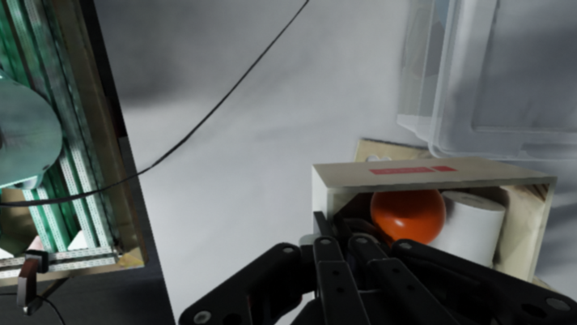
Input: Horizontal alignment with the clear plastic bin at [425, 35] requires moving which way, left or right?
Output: right
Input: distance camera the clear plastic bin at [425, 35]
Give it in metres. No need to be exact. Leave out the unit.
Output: 0.27
